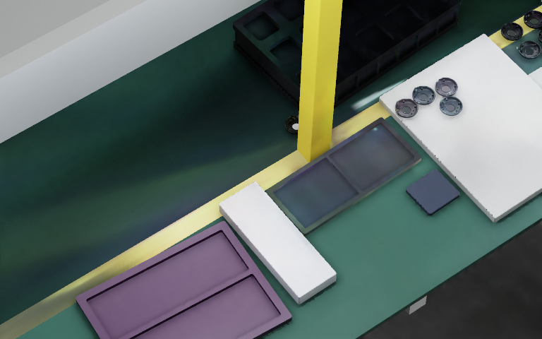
(1) Guess how far the dark tray at (307, 194) is from the lens. Report lengths in centimeters. Roughly is fine. Don't use digits.
Solution: Two hundred ninety-four centimetres
(2) For the log: distance between pixel (267, 85) and the dark tray at (307, 194) in centimeters? Roughly is fine. Don't use digits.
Solution: Twenty-six centimetres
(3) i need the depth for the white rectangular block at (239, 209)
Report lengths in centimeters. Roughly is fine. Don't use digits.
Solution: Two hundred eighty-nine centimetres
(4) Depth of pixel (325, 104) from the viewer in centimeters? Roughly is fine. Don't use digits.
Solution: Two hundred eighty-four centimetres
